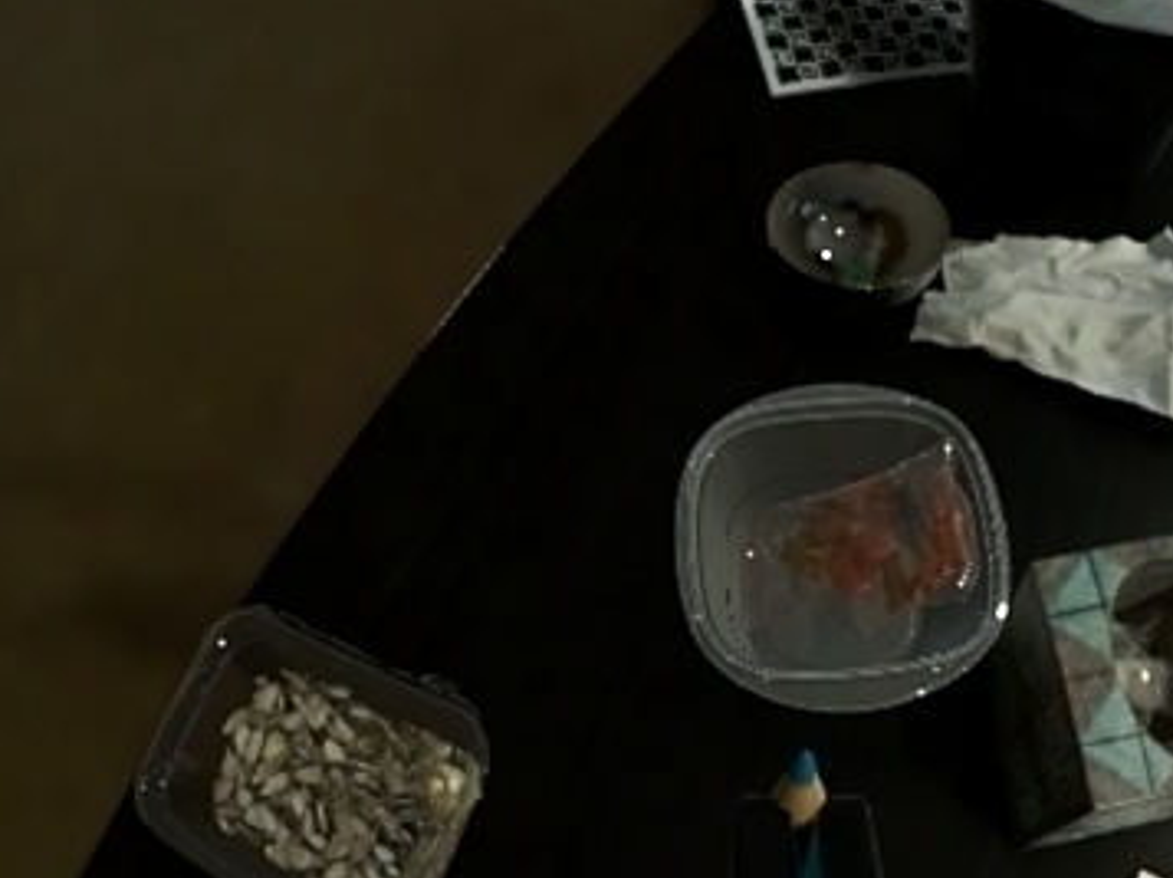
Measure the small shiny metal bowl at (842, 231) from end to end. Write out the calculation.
Real size ~ 12.3 cm
Edge pixels: (769, 236), (948, 236)
Size in the image = 948 - 769 = 179 px
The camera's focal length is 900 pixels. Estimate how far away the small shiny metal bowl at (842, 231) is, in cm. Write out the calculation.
Distance from the camera = focal length * real size / size in the image = 900 * 12.3 / 179 = 61.8 cm
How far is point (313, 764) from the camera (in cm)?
45.1
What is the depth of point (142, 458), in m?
0.41
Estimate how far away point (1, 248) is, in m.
0.29
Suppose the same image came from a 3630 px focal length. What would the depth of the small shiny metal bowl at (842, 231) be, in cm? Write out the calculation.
Distance from the camera = focal length * real size / size in the image = 3630 * 12.3 / 179 = 249.4 cm
